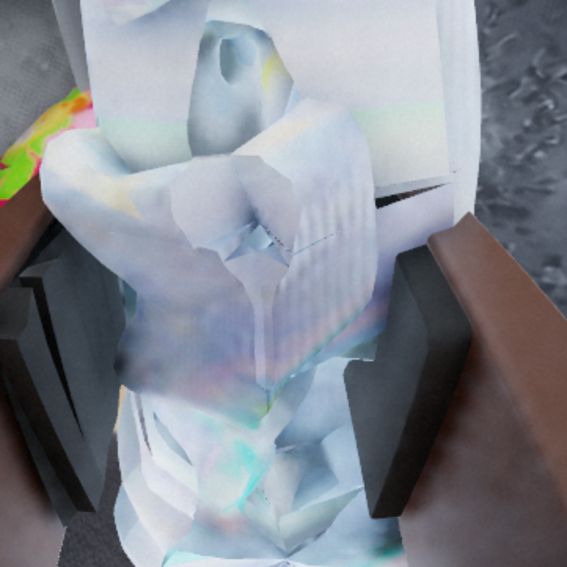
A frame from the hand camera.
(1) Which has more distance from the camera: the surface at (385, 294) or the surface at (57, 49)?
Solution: the surface at (57, 49)
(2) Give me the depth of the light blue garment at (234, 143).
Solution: 0.044 meters
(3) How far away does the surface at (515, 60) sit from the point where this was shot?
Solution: 0.230 meters
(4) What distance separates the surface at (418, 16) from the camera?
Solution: 0.028 meters
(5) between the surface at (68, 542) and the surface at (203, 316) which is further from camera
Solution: the surface at (68, 542)
